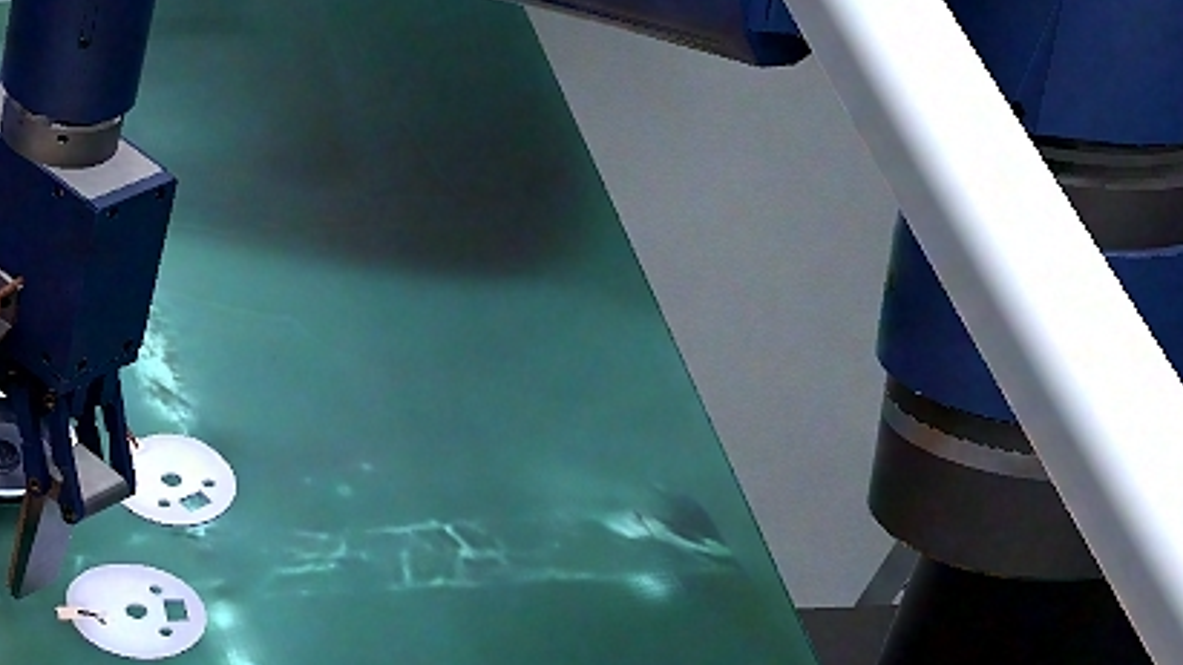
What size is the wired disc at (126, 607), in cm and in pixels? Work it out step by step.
Real size ≈ 5.6 cm
Endpoints: (73, 581), (195, 642)
Apparent size = √((195 - 73)² + (642 - 581)²) = 136 px
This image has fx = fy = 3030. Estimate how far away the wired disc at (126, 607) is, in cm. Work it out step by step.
Depth = focal length × real size / apparent size = 3030 × 5.6 / 136 = 124.8 cm
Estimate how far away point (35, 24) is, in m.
1.009
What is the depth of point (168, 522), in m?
1.240
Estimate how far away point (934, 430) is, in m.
0.761
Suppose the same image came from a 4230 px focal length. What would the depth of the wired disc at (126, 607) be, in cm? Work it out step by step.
Depth = focal length × real size / apparent size = 4230 × 5.6 / 136 = 174.2 cm
